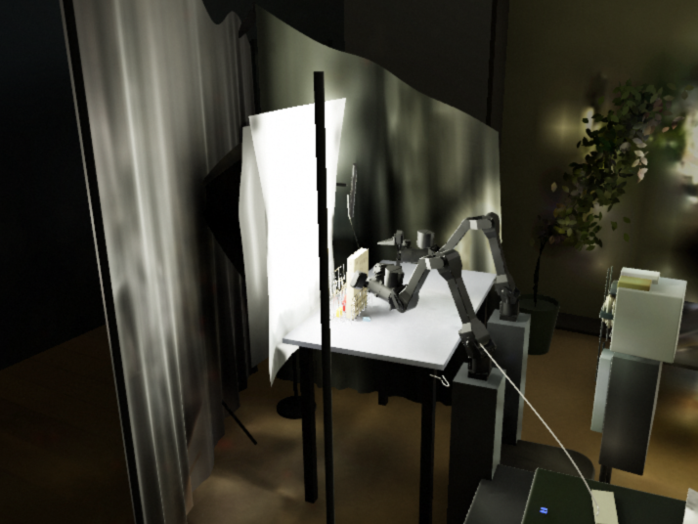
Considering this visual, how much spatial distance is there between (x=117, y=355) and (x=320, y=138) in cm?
85.6

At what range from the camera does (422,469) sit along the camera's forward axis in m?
2.373

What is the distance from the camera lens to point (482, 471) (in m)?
2.094

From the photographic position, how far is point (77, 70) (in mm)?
1548

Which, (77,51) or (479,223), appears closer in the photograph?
(77,51)

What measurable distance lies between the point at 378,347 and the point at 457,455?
0.439 meters

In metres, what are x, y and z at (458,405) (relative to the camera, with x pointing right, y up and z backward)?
(0.346, -0.450, -2.058)

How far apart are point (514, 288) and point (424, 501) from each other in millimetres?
858

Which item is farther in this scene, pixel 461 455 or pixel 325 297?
pixel 461 455

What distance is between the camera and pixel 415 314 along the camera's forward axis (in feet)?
8.383

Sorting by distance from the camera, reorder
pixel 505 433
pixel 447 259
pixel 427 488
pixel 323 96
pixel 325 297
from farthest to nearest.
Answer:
pixel 505 433 > pixel 427 488 > pixel 447 259 > pixel 325 297 > pixel 323 96

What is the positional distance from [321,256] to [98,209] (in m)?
0.607

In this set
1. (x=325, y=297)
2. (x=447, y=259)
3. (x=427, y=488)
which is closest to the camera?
(x=325, y=297)

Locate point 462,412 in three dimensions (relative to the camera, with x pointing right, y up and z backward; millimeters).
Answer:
(358, -472, -2060)

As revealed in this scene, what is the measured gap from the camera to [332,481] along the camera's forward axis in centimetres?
166.1

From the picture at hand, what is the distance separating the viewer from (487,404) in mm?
2017

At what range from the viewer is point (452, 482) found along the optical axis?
2.152 m

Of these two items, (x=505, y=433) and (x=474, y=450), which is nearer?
(x=474, y=450)

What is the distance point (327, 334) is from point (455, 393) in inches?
27.09

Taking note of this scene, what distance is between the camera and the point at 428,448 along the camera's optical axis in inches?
91.95

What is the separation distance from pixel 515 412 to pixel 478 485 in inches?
19.72

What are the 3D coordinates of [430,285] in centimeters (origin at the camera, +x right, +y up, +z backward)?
(35.6, -10.4, -285.6)

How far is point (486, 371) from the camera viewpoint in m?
2.044
